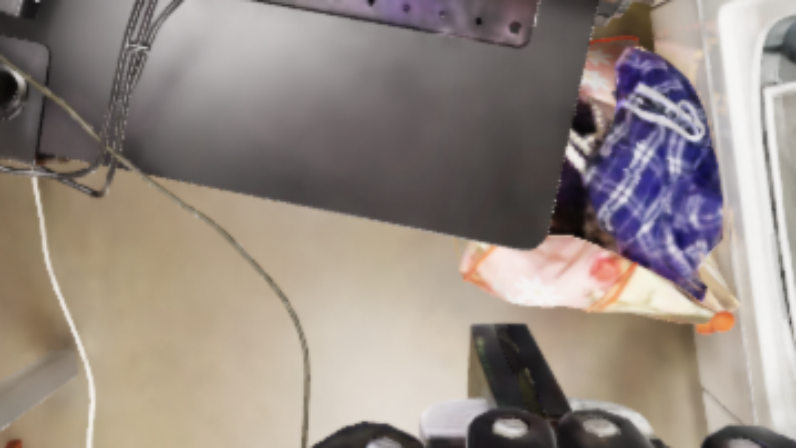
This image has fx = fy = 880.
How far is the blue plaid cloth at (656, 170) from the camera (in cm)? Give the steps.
Real size ≈ 18.8 cm
Endpoints: (596, 151), (720, 190)
Size in the image = √((720 - 596)² + (190 - 151)²) = 130 px
Distance from the camera = focal length × real size / size in the image = 880 × 18.8 / 130 = 127.3 cm
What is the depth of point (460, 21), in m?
0.61
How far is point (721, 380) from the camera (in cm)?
145.3
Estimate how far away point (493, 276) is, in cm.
148.4
